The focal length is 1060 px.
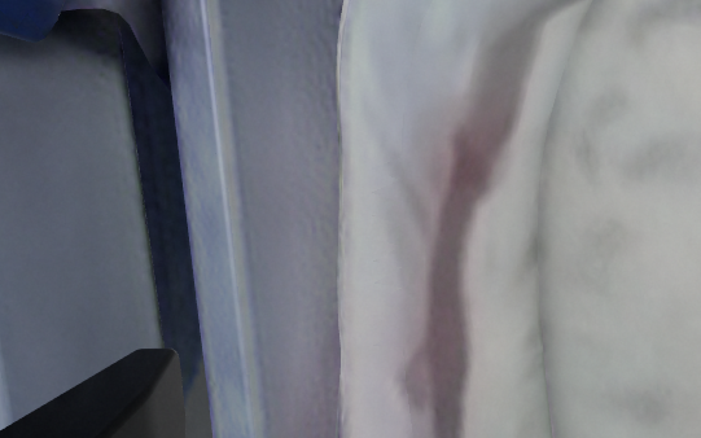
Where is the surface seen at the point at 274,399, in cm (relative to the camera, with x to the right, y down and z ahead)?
(-2.0, 4.7, 27.4)

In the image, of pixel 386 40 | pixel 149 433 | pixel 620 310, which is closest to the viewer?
pixel 149 433

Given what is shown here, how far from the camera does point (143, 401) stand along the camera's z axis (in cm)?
9.4

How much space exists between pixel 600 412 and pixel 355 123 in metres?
0.094

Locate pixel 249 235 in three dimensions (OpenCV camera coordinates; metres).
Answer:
(-0.025, 0.004, 0.268)

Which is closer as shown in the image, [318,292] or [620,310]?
[620,310]

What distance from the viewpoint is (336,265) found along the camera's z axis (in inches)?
11.27

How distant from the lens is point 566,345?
25.7 cm

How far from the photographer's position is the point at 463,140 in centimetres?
23.7

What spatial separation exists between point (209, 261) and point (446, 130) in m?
0.076

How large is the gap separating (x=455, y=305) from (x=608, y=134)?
0.053m

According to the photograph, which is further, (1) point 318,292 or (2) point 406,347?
(1) point 318,292

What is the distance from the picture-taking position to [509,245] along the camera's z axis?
0.836 ft

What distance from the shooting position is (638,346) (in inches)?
9.39

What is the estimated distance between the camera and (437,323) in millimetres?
243

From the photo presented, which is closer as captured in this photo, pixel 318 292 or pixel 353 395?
pixel 353 395

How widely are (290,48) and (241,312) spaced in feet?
0.226

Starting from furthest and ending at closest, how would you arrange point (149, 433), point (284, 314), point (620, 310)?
point (284, 314)
point (620, 310)
point (149, 433)

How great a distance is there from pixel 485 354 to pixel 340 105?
71 millimetres

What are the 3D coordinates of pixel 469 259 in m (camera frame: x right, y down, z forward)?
(0.028, 0.010, 0.247)

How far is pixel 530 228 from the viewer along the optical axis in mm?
258

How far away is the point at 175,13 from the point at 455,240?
0.297 feet

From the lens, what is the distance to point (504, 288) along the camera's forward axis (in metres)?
0.256
